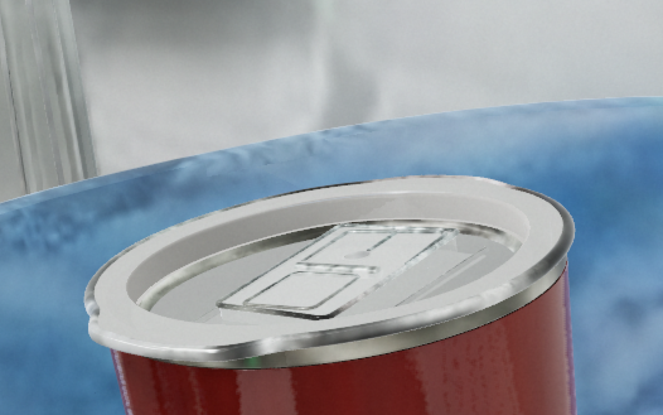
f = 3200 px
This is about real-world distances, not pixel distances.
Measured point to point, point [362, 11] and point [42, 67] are eighteen centimetres apart.
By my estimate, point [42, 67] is one hundred sixty-one centimetres from the camera.
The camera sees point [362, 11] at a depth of one hundred fifty-two centimetres.
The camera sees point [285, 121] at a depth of one hundred fifty-seven centimetres.
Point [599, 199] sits one hundred thirty-four centimetres from the camera.
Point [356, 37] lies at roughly one hundred fifty-three centimetres from the camera.
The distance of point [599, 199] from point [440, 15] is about nineteen centimetres.
